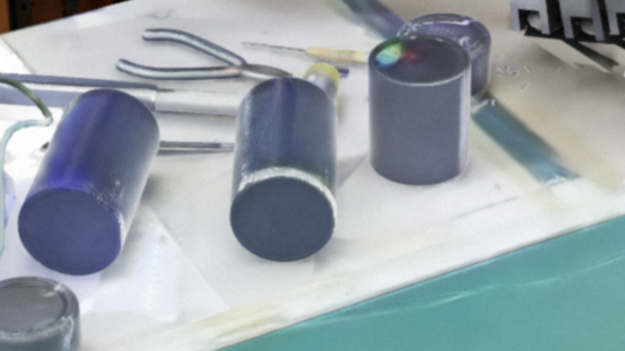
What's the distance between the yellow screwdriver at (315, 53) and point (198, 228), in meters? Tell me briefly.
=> Best guess: 0.22 m.
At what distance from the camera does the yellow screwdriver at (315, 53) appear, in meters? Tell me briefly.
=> Depth: 1.67 m.
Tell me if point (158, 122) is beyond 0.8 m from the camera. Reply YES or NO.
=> YES
